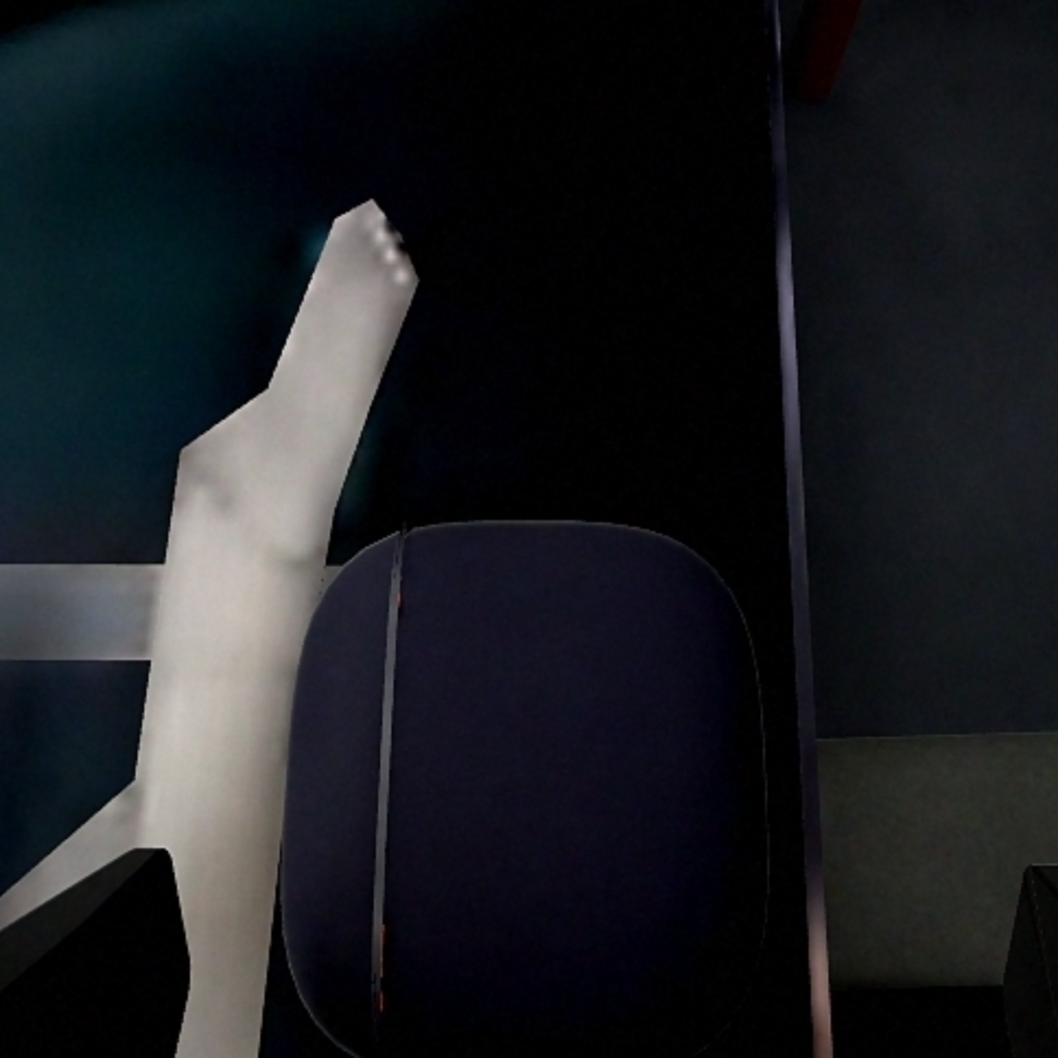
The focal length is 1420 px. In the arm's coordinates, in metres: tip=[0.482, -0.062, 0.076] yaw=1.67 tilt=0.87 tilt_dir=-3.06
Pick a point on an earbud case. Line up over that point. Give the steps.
Earbud case: pixel (536, 722)
Spot straight below the gripper: (592, 938)
Error right in the picture ≈ -0.005 m
Error up in the picture ≈ 0.020 m
Picture right, in the arm's axes = (cos(yaw), sin(yaw)) = (cos(1.67), sin(1.67)) = (-0.099, 0.995)
Picture up, in the arm's axes = (-sin(yaw), cos(yaw)) = (-0.995, -0.099)
Move = error right × picture right + error up × picture up = -0.005 × (-0.099, 0.995) + 0.020 × (-0.995, -0.099) = (-0.019, -0.007) m
New position = tip + move = (0.482, -0.062) + (-0.019, -0.007) = (0.463, -0.069) m
Distance to move = √((-0.019)² + (-0.007)²) = 0.02025 m
Already lined up (within 0.02 m)? 0.02025 ≥ 0.02, so no
